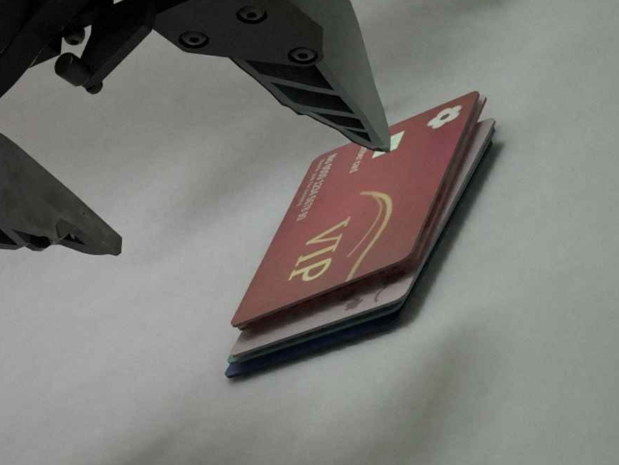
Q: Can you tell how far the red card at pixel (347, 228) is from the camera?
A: 70.3 cm or so.
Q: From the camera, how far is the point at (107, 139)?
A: Approximately 92.5 cm.
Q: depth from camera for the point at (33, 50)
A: The depth is 55.5 cm.
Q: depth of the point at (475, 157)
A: Somewhere near 71.1 cm.
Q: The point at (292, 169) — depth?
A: Somewhere near 80.2 cm.
